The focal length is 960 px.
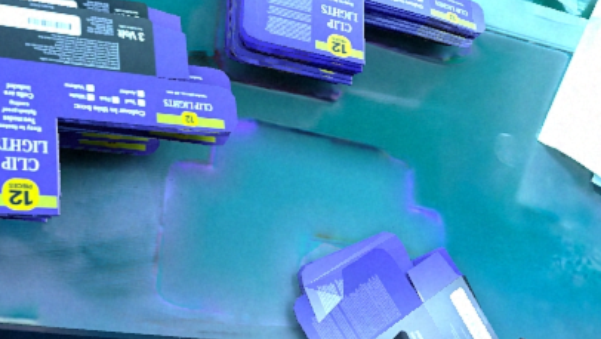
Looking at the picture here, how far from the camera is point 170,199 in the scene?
673 mm

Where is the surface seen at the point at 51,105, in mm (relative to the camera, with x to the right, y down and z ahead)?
(-143, -37, 570)

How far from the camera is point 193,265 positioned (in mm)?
664

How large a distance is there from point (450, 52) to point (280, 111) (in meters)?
0.181

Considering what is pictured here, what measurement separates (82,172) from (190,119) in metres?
0.092

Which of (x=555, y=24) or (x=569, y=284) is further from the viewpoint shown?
(x=555, y=24)

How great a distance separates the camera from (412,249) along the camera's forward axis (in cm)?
74.1

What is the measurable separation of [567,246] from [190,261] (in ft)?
1.099

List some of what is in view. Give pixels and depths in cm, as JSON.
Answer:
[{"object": "flat purple box", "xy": [326, 0], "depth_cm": 72.1}]

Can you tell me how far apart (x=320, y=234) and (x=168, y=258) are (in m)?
0.117

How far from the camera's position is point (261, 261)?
0.686m

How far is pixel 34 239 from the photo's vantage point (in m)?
0.627

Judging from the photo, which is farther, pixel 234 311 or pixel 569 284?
pixel 569 284

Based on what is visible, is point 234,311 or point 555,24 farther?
point 555,24

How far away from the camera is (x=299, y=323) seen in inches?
26.52

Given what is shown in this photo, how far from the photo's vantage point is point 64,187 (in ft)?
2.115

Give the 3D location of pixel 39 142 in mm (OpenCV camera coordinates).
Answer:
(-146, -15, 558)

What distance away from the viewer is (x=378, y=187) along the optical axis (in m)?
0.746
